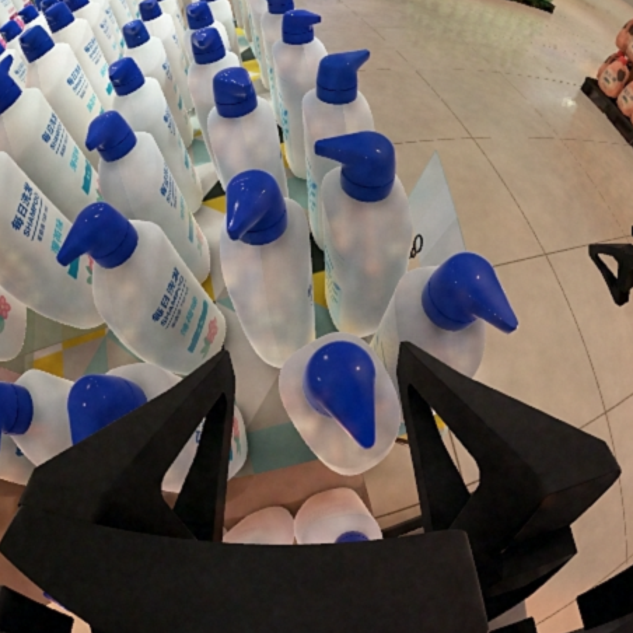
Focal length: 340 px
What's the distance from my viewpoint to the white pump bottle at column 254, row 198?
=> 174 millimetres from the camera.
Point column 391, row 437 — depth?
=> Looks like 197 millimetres.
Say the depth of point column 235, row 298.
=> The camera is 229 millimetres from point column 235, row 298.
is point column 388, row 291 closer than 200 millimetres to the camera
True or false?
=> False
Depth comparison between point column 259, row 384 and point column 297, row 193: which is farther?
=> Point column 297, row 193 is deeper.
